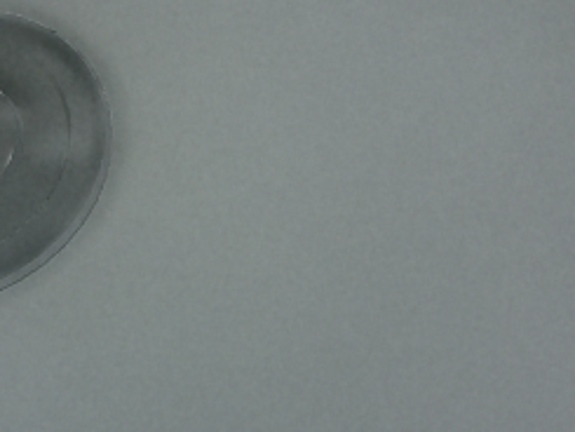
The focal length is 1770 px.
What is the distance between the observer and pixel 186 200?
1.146 ft

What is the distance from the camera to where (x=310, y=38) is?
1.191ft

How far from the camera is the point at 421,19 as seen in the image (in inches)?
14.25

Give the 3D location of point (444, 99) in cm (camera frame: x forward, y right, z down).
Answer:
(35.3, 3.1, -2.3)

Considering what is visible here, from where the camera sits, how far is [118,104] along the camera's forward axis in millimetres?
361

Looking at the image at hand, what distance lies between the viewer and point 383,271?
337mm

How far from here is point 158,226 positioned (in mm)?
347

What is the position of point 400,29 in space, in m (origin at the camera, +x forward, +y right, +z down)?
(0.362, 0.023, -0.038)

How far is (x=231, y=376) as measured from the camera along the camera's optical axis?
33.1 centimetres

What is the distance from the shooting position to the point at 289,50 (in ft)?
1.19

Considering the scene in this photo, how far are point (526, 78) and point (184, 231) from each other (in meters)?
0.07

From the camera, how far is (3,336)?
340 millimetres

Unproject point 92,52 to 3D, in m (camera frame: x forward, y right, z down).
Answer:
(0.368, -0.041, -0.034)
